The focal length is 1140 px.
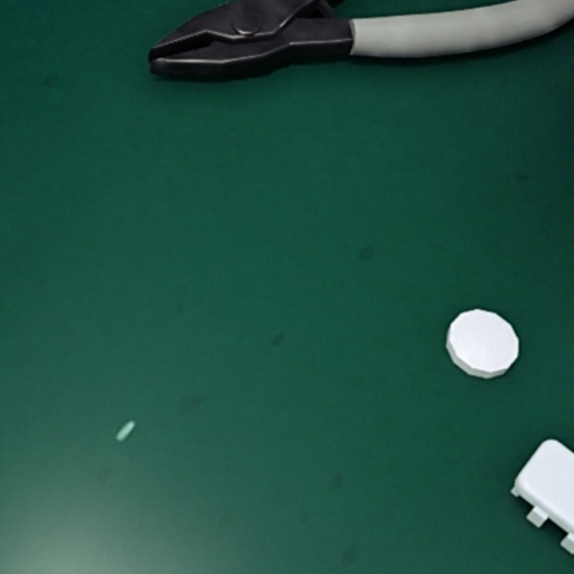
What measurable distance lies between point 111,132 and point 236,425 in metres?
0.077

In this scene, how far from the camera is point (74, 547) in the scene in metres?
0.204

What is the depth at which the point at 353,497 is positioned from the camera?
217 mm

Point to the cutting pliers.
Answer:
[282, 18]

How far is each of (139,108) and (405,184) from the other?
0.209 ft

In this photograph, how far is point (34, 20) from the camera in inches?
10.72

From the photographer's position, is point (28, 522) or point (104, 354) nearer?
point (28, 522)

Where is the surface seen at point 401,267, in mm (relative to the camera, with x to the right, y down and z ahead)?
(25, -4, 249)

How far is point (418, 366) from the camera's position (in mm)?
236

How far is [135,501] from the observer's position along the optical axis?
21.0cm

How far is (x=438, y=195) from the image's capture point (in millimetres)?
263

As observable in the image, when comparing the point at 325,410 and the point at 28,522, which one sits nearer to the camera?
the point at 28,522

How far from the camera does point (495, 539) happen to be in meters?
0.217

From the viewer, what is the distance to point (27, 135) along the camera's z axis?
9.96 inches

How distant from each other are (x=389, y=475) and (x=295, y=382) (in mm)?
26

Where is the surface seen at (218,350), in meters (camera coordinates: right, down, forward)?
(-0.014, 0.013, 0.230)

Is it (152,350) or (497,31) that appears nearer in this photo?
(152,350)

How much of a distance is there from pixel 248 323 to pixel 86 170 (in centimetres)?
5.1
